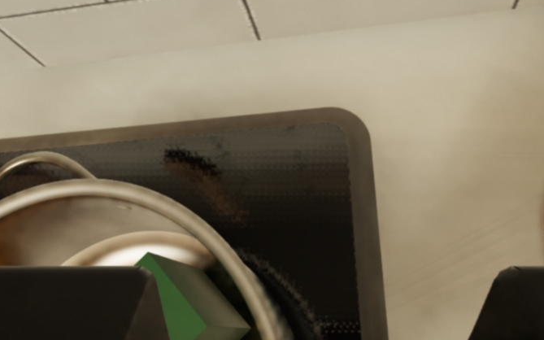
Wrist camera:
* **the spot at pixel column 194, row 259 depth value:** 17.7 cm
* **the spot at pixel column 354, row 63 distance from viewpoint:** 19.9 cm
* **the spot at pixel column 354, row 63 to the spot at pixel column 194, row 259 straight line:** 9.6 cm
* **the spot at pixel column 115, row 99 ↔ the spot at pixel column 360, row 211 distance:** 11.3 cm
